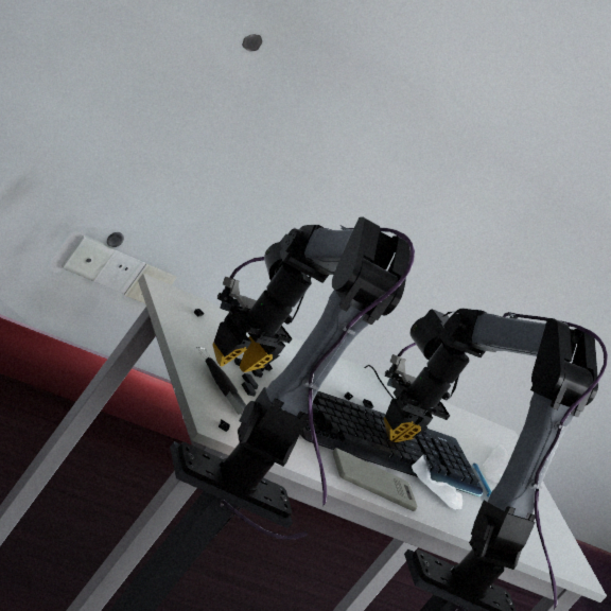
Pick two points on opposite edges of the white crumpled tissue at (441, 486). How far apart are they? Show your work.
Real size: about 11.2 cm
Edges: (417, 461), (461, 508)
Size in the image = sqrt((461 - 417)^2 + (508 - 461)^2) = 64 px
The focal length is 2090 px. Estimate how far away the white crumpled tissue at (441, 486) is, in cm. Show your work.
Distance = focal length * real size / size in the image = 2090 * 11.2 / 64 = 365.8 cm
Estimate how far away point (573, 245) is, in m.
4.86
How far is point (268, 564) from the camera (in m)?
4.69
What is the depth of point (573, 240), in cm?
484.7
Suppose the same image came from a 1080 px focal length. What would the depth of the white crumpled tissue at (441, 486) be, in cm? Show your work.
Distance = focal length * real size / size in the image = 1080 * 11.2 / 64 = 189.0 cm
